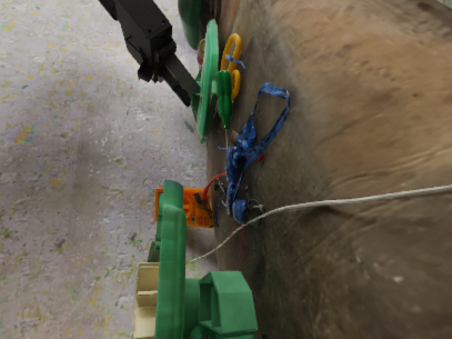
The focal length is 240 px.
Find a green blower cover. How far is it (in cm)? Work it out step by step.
Location: (202, 98)
Endpoints: (197, 133), (217, 25)
Size in the image = √((217 − 197)² + (133 − 25)²) = 110 px
Physical size ≈ 19.1 cm
Depth = focal length × physical size / size in the image = 240 × 19.1 / 110 = 41.7 cm
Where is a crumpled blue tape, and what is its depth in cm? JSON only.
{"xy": [230, 168], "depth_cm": 31.8}
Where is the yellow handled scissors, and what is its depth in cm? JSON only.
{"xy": [239, 45], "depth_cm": 31.8}
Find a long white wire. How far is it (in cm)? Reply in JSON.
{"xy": [369, 198], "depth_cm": 13.1}
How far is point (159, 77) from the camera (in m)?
0.471
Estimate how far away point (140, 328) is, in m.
0.197
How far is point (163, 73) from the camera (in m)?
0.472
